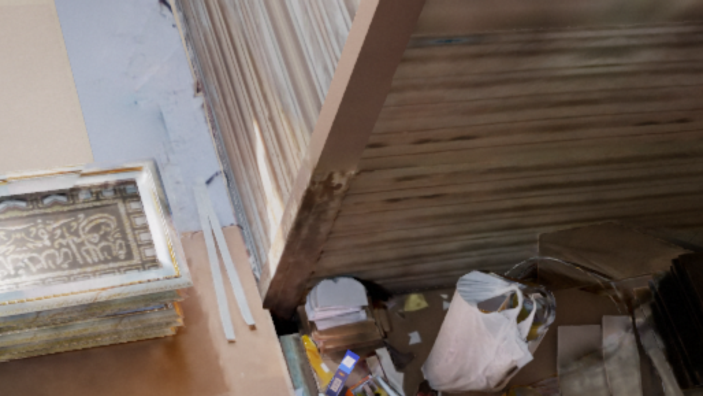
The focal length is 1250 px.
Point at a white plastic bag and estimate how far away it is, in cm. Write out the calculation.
Position in the image: (479, 359)
Edge pixels: (467, 391), (513, 278)
Span in the image = √((513 - 467)² + (391 - 278)²) = 122 px
Real span ≈ 23.7 cm
Depth = focal length × real span / span in the image = 1250 × 23.7 / 122 = 242.8 cm
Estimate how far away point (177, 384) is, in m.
2.273
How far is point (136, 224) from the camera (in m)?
2.201
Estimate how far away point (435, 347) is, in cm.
241.0
